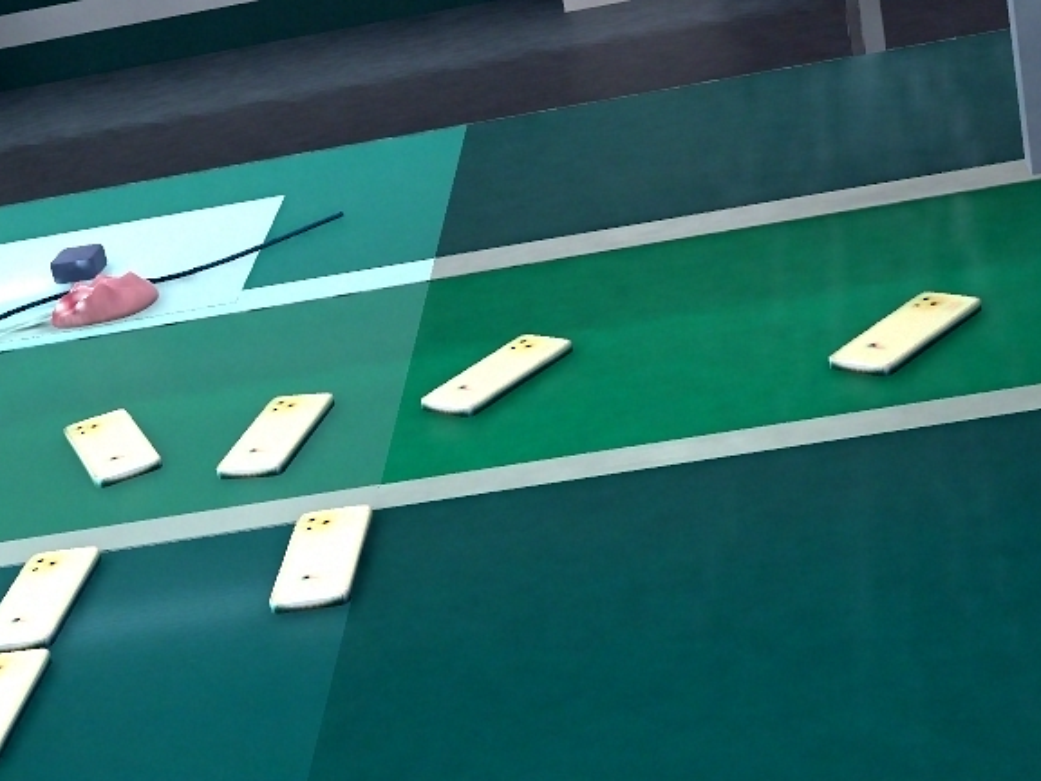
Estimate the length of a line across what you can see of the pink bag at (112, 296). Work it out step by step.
Physical size ≈ 9.0 cm
Opposite edges: (54, 308), (156, 288)
Apparent size = √((156 - 54)² + (308 - 288)²) = 104 px
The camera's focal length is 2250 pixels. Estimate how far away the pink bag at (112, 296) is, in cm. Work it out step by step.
Distance from the camera = focal length × physical size / apparent size = 2250 × 9.0 / 104 = 194.7 cm
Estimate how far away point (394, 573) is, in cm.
137.5
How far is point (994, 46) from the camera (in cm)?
214.9
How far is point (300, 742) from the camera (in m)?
1.21
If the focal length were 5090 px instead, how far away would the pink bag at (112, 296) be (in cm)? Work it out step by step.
Distance from the camera = focal length × physical size / apparent size = 5090 × 9.0 / 104 = 440.5 cm
